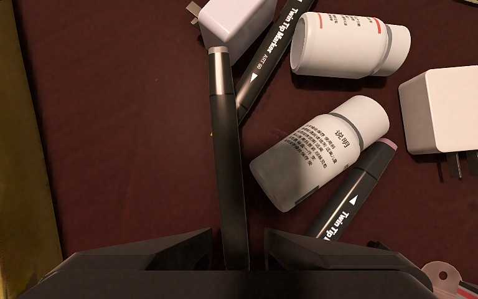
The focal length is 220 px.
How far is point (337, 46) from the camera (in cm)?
11.8
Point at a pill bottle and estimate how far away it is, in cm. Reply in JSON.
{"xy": [340, 137], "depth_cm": 11.3}
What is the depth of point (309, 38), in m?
0.117
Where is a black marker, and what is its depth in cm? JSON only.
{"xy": [232, 217], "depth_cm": 11.8}
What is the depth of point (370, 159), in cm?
13.1
